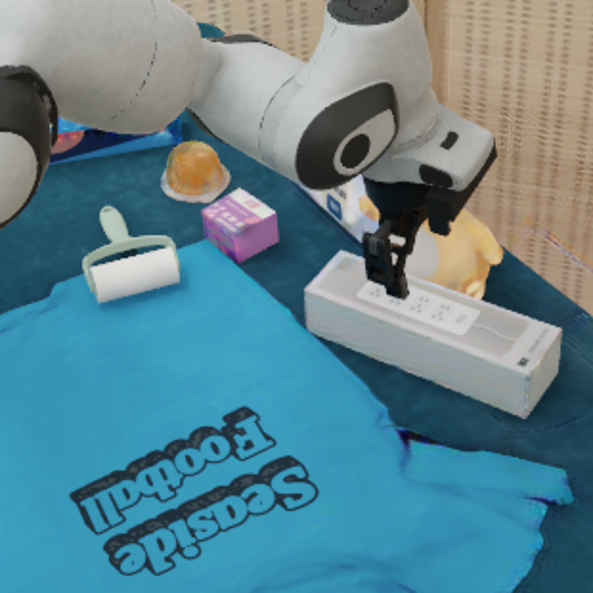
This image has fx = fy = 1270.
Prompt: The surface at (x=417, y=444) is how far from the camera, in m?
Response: 1.31 metres.

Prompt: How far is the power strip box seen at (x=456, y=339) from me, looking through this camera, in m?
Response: 1.34 metres.

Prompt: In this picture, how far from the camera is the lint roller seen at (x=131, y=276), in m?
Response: 1.48 metres.

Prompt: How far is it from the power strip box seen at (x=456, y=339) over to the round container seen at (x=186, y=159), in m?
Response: 0.48 metres.

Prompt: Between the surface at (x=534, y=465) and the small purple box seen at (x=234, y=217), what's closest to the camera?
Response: The surface at (x=534, y=465).

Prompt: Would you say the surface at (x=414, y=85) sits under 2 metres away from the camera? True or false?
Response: True.

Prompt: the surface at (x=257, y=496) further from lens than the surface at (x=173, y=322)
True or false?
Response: False.

